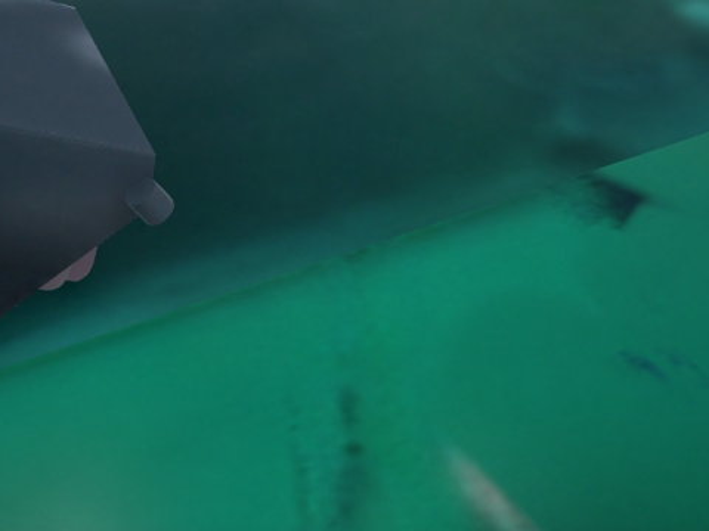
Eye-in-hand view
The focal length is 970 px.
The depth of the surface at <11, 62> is twenty-four centimetres.
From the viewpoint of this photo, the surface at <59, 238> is twenty-three centimetres away.
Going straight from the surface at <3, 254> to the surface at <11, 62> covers five centimetres.
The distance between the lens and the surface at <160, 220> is twenty-three centimetres.
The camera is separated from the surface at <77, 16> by twenty-eight centimetres.
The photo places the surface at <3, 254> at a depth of twenty-three centimetres.
